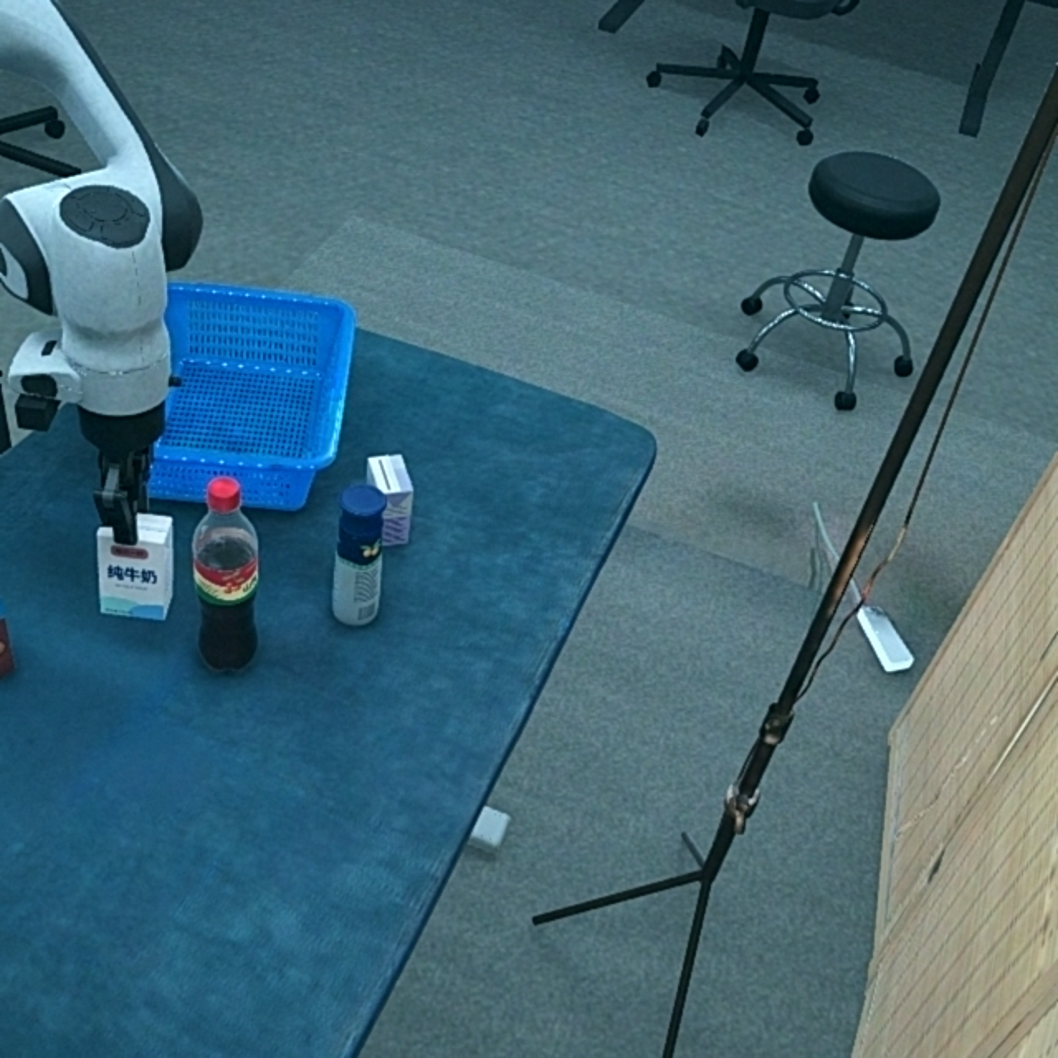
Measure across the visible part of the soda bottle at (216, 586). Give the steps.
Physical size ≈ 6.1 cm
Edge pixels: (195, 587), (257, 586)
Size in pixels = √((257 − 195)² + (587 − 586)²) = 62 px
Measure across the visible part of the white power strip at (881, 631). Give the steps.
Physical size ≈ 15.6 cm
Edge pixels: (868, 606), (901, 669)
Size in pixels = √((901 − 868)² + (669 − 606)²) = 71 px
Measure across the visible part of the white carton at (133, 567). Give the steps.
Physical size ≈ 6.8 cm
Edge pixels: (99, 567), (171, 567)
Size in pixels = 171 − 99 = 72 px
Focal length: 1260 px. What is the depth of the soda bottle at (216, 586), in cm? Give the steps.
Distance = focal length × physical size ÷ size in pixels = 1260 × 6.1 ÷ 62 = 124.0 cm
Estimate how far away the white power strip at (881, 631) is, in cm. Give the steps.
Distance = focal length × physical size ÷ size in pixels = 1260 × 15.6 ÷ 71 = 276.8 cm
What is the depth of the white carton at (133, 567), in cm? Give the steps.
Distance = focal length × physical size ÷ size in pixels = 1260 × 6.8 ÷ 72 = 119.0 cm
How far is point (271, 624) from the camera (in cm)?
139.3
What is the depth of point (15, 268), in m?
1.037
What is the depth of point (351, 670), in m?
1.362
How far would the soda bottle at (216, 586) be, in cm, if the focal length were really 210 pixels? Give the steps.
Distance = focal length × physical size ÷ size in pixels = 210 × 6.1 ÷ 62 = 20.7 cm
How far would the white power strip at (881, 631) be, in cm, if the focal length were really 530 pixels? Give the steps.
Distance = focal length × physical size ÷ size in pixels = 530 × 15.6 ÷ 71 = 116.5 cm
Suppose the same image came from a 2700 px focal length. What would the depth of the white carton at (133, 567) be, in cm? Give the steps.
Distance = focal length × physical size ÷ size in pixels = 2700 × 6.8 ÷ 72 = 255.0 cm
